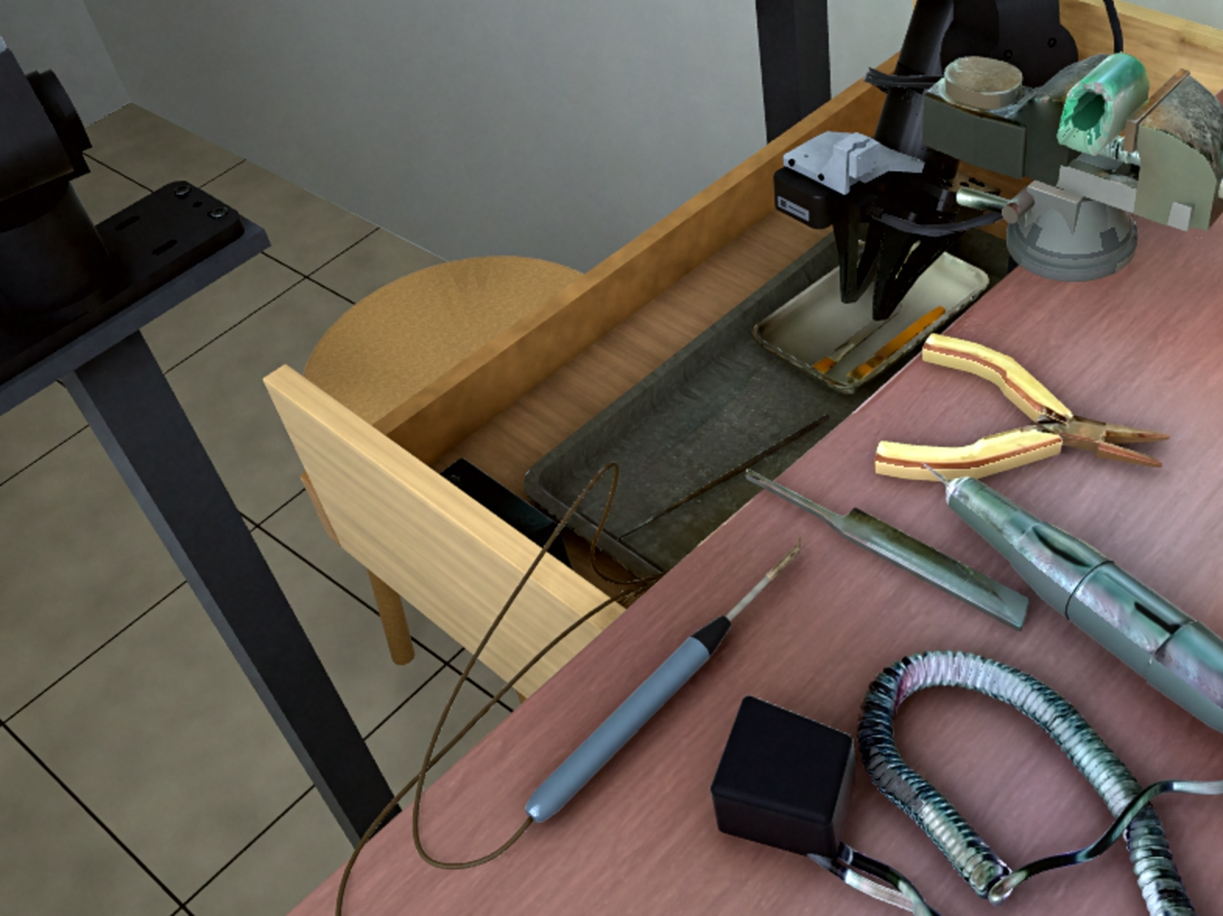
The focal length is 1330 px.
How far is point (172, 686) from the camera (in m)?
1.692
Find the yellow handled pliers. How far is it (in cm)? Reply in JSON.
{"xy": [1038, 398], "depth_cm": 60.8}
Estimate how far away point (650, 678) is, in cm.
52.1
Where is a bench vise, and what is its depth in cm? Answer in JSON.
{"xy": [1085, 248], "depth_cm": 66.7}
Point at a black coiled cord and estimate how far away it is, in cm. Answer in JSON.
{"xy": [944, 827], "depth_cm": 46.4}
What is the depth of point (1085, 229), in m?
0.663
